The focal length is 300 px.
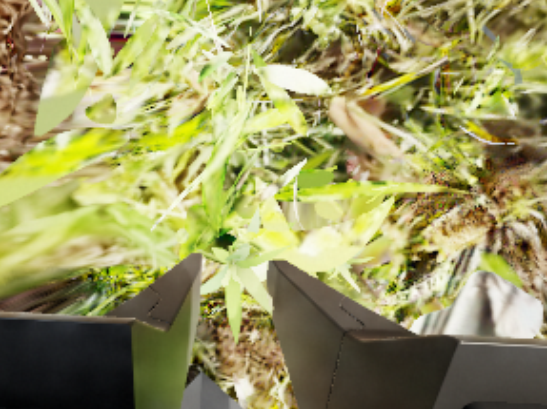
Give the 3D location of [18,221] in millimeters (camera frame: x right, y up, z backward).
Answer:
(-146, -10, -139)

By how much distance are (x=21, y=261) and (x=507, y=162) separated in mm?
289

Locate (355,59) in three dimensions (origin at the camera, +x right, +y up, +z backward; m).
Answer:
(0.045, 0.092, -0.216)

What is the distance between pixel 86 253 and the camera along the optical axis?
0.175m

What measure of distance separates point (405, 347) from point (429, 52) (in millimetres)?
198

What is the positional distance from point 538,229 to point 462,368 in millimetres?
225

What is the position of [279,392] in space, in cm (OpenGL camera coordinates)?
(-0.2, -14.2, -23.0)

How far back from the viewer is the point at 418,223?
0.237 metres

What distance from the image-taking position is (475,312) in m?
0.224

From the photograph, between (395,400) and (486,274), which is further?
(486,274)

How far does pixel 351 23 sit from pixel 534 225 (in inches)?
6.69

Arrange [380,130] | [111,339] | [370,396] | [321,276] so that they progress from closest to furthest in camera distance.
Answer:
1. [111,339]
2. [370,396]
3. [380,130]
4. [321,276]

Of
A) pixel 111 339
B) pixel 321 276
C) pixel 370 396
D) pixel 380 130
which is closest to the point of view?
pixel 111 339

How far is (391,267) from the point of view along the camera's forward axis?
243 millimetres

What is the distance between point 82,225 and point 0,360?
165 mm

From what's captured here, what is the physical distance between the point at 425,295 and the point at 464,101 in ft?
0.417

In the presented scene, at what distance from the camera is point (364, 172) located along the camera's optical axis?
0.225 m

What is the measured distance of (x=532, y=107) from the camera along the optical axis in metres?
0.204

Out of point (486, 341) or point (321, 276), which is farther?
point (321, 276)

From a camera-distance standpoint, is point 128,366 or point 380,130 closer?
point 128,366

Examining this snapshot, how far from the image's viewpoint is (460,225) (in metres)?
0.237

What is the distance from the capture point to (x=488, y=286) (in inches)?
8.82

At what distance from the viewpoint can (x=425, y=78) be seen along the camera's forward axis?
205 mm
